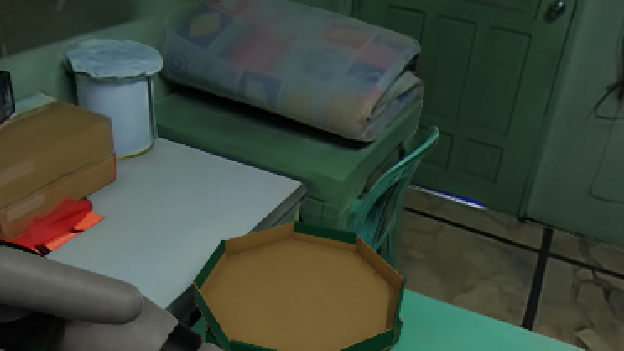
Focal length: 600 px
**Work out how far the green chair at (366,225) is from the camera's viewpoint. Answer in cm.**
181.4cm

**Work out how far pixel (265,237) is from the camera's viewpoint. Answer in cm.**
110.9cm

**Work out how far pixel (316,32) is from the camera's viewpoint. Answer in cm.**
157.6cm

